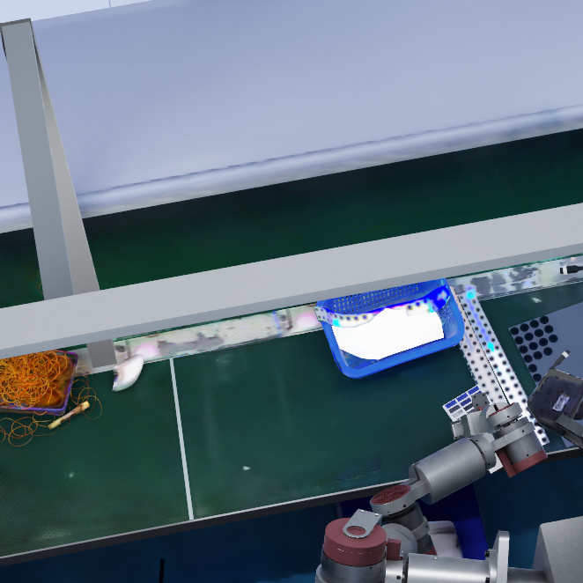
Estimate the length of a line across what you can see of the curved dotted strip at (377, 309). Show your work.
Real size ≈ 24.8 cm
Edge pixels: (317, 319), (448, 298)
Size in the image = √((448 − 317)² + (319 − 298)²) = 133 px
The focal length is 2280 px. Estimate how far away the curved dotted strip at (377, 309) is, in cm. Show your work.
Distance from the camera = focal length × real size / size in the image = 2280 × 24.8 / 133 = 425.1 cm
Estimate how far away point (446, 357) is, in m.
4.296
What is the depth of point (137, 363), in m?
4.264
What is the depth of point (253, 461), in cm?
421.3
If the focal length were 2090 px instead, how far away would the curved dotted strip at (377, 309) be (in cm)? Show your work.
Distance from the camera = focal length × real size / size in the image = 2090 × 24.8 / 133 = 389.7 cm
